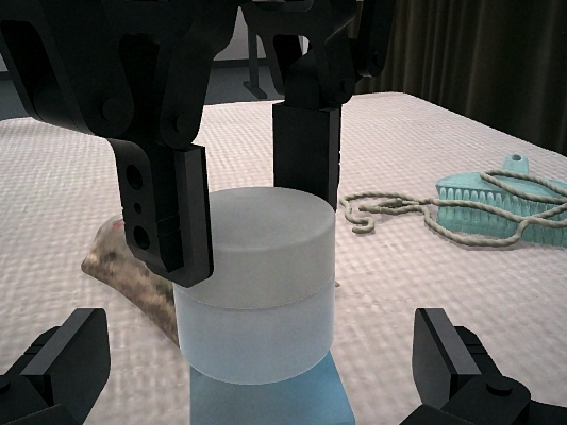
estimated 3D distance, the pale round jar near (223, 334) to pixel (201, 266) (centimetres) = 2.4
pixel (285, 398) compared to pixel (209, 330), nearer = pixel (209, 330)
spatial distance pixel (486, 405) to pixel (276, 277) (centimetres) = 6.4
the pale round jar near (223, 334) z-depth (centimetres) = 16.2
dist pixel (285, 398) to pixel (460, 377) (centimetres) = 8.0
distance camera to pixel (201, 266) (centimetres) = 15.0
